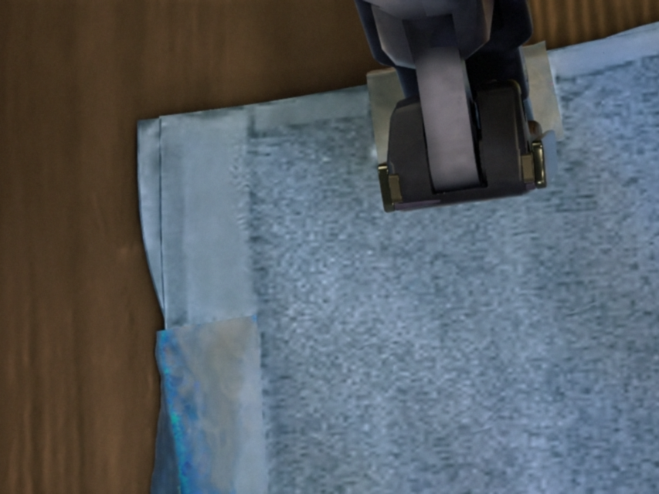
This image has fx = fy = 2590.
Measure pixel (575, 65) to pixel (378, 144), straight line.
(1) 54mm
(2) 26mm
Answer:
(1) 54mm
Is the camera more than 470mm away from pixel (623, 173)?
(1) No
(2) Yes
Answer:
(2) Yes
Distance from camera to pixel (378, 144): does it exceed 360mm?
(1) Yes
(2) No
Answer:
(1) Yes
Estimate depth: pixel (291, 390).
(1) 325mm
(2) 643mm
(3) 165mm
Answer:
(2) 643mm
